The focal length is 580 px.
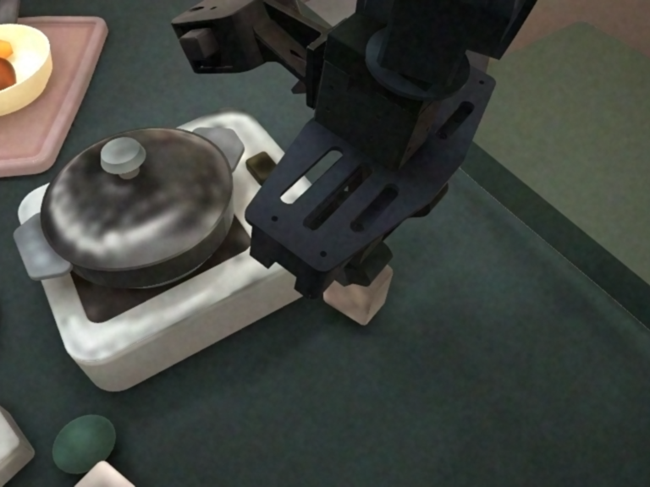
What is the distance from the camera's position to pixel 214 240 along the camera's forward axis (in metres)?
0.334

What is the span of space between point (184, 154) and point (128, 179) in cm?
3.8

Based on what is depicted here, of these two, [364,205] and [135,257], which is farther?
[135,257]

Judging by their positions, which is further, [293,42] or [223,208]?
[223,208]

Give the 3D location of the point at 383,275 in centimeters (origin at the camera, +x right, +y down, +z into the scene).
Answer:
(3.4, 1.8, 33.7)

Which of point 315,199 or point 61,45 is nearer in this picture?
point 315,199

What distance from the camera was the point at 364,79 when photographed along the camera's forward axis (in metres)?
0.226

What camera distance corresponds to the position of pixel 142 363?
0.341 m

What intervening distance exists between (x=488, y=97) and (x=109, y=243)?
0.212m

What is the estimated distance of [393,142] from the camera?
238 mm

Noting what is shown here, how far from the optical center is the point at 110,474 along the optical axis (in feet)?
0.988

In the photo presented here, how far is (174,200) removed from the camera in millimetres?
323

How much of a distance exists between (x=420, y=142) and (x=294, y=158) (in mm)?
56

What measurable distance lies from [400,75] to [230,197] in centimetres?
15.5

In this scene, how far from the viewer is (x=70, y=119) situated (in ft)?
1.646

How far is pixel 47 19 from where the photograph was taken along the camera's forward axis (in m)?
0.589

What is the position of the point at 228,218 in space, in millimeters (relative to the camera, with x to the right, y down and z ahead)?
(-58, -15, 342)
